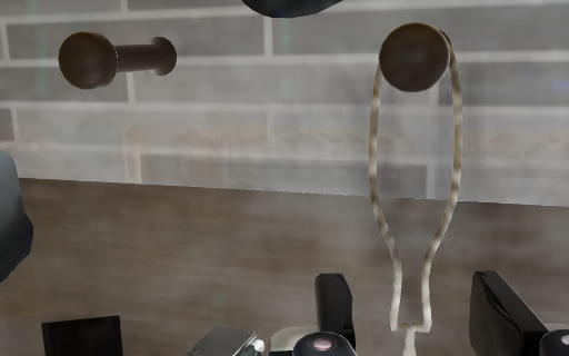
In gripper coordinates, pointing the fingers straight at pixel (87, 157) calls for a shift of 114 mm to the left and 24 mm up.
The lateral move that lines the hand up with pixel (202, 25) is 64 mm to the left.
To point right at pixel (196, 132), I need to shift 68 mm to the left and 36 mm up.
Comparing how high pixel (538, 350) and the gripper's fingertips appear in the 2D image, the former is lower.
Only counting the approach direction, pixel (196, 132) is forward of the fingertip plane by 64 mm.
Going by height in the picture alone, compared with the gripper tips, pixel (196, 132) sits higher.
